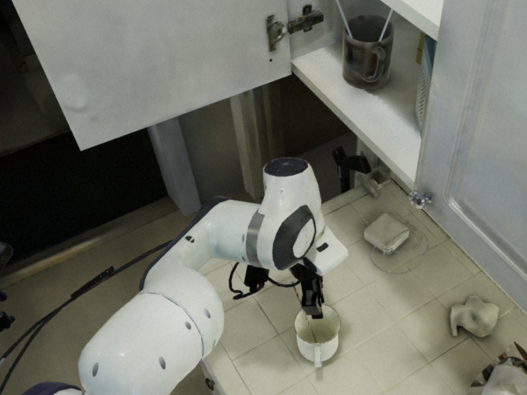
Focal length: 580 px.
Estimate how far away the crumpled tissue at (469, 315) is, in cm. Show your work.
True span: about 9.6 cm
Endpoints: (450, 314), (497, 317)
Span in the image = sqrt((497 - 450)^2 + (317 - 314)^2) = 47 px
Depth = focal length * true span / span in the image = 580 * 9.6 / 47 = 118.5 cm
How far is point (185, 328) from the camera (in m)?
0.641
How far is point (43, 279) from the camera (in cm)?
242.0
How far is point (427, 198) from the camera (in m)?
0.773
